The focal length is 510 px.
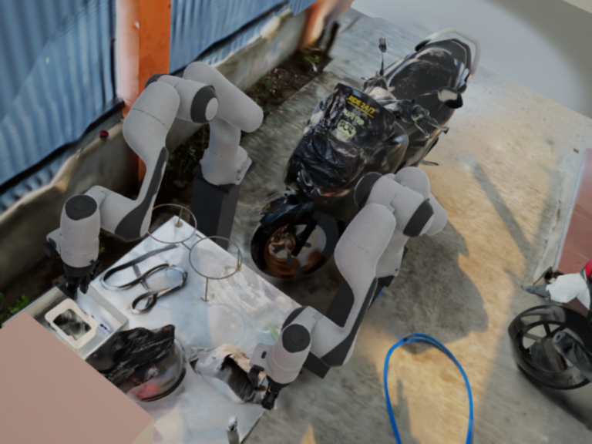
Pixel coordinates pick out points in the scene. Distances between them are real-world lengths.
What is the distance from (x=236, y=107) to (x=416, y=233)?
741 mm

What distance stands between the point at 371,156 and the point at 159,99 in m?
1.113

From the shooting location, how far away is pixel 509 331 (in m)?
2.703

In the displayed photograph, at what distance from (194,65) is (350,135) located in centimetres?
87.1

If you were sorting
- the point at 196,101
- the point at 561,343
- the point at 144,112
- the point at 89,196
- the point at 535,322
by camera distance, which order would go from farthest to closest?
the point at 535,322 > the point at 561,343 > the point at 196,101 > the point at 144,112 > the point at 89,196

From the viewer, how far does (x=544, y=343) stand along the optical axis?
2601mm

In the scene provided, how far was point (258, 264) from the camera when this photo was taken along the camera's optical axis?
264.6 centimetres

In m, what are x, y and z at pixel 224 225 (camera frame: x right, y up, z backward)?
(-0.308, -0.015, -2.196)

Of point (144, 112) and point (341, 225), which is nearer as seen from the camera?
point (144, 112)

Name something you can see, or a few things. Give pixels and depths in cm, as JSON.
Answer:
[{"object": "white plastic bag", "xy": [560, 295], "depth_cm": 247.3}, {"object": "coiled belts", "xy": [139, 297], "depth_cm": 158.7}, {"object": "black plastic bag", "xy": [311, 159], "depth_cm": 220.1}, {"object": "parked motorcycle", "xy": [547, 370], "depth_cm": 264.7}, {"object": "white plastic tub", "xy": [55, 313], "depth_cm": 146.4}]

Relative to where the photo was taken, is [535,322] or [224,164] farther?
[535,322]

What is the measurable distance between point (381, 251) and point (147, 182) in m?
0.613

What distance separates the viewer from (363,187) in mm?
1318

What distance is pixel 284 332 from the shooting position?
1.225m

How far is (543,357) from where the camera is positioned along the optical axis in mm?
2623

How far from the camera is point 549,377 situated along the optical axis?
105.13 inches

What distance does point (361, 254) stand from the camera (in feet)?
4.059

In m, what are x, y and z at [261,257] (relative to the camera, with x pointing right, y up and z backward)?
(-0.176, -0.180, -2.609)
